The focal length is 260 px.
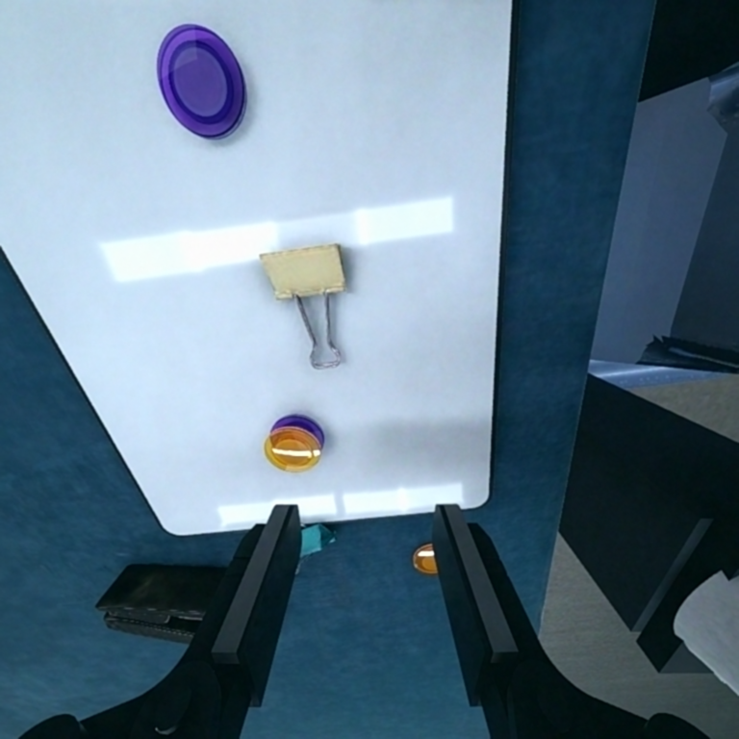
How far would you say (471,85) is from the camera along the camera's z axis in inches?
3.76

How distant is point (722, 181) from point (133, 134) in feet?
1.27

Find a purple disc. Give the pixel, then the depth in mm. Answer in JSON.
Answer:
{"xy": [204, 76], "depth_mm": 90}

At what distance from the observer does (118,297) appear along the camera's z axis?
0.12 meters

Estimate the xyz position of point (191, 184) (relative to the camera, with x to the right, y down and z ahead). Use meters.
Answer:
(-0.074, -0.076, 0.107)

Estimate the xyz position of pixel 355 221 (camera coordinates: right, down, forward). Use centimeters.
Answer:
(-0.6, -6.4, 11.1)

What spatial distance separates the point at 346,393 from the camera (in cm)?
14.1

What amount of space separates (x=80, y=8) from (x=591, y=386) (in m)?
0.55

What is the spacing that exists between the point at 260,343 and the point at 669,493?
32.0 centimetres

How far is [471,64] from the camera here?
0.09 metres

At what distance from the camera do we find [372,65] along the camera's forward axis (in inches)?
3.69

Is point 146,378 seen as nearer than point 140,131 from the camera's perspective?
No

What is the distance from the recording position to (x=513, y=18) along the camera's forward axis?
0.09 meters

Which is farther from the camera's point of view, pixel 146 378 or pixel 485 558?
pixel 146 378

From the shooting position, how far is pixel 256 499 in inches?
6.62

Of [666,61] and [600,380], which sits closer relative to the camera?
[666,61]

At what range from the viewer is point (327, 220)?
0.365ft

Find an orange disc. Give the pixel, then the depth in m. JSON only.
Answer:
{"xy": [285, 449], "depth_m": 0.137}

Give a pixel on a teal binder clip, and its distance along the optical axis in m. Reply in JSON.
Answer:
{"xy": [315, 544], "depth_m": 0.164}

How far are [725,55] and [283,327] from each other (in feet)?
1.64

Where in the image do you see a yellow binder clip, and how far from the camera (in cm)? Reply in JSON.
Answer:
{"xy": [287, 270], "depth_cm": 10.8}
